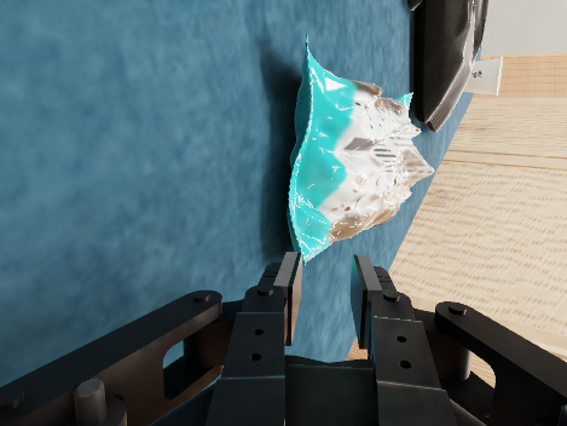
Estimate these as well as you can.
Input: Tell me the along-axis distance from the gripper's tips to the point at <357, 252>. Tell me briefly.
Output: I'd say 22 centimeters.
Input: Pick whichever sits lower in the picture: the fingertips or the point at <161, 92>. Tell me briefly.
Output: The fingertips are lower in the picture.
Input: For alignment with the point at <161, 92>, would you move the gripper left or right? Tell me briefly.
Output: It's left for the point at <161, 92>.
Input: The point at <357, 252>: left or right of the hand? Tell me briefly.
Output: Right, I think.
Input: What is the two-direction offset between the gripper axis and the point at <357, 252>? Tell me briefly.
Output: It's 3 centimeters right and 7 centimeters down.
